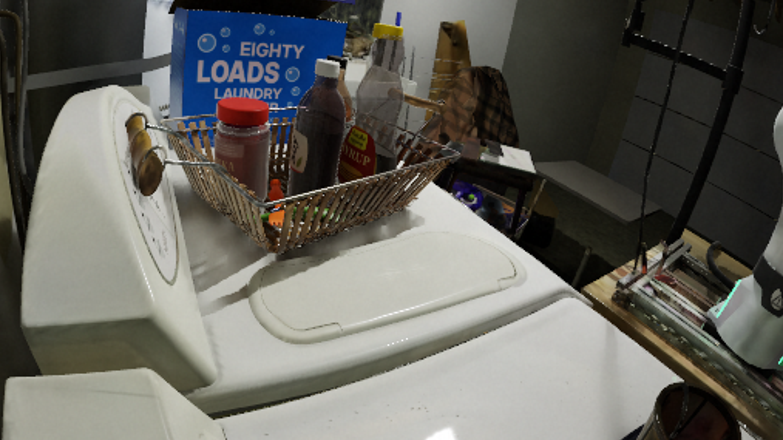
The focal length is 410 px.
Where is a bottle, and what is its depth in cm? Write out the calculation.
Pixel: (314, 148)
Opposite edges: (293, 125), (344, 133)
Size in pixels = √((344 − 293)² + (133 − 125)²) = 52 px
True size ≈ 6.4 cm
Distance from the camera = focal length × true size ÷ size in pixels = 410 × 6.4 ÷ 52 = 50.5 cm
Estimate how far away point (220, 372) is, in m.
0.277
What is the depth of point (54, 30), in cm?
69.1
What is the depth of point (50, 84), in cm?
70.0
